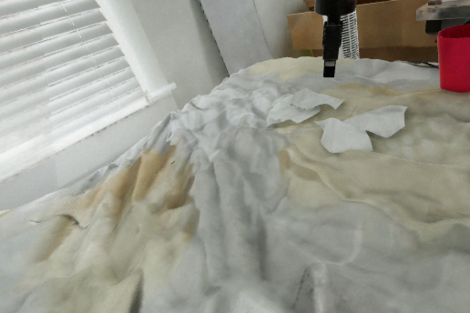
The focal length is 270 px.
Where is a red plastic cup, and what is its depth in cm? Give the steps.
Location: (462, 75)
Edges: (466, 24), (466, 92)
Size in the image = 92 - 24 = 68 px
Actual size ≈ 12.2 cm
Depth = focal length × actual size / size in the image = 270 × 12.2 / 68 = 48.4 cm
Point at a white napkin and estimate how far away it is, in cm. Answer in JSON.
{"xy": [285, 108], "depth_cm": 61.2}
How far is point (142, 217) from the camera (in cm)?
45.1
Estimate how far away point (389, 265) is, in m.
0.296
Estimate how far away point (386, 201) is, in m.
0.357
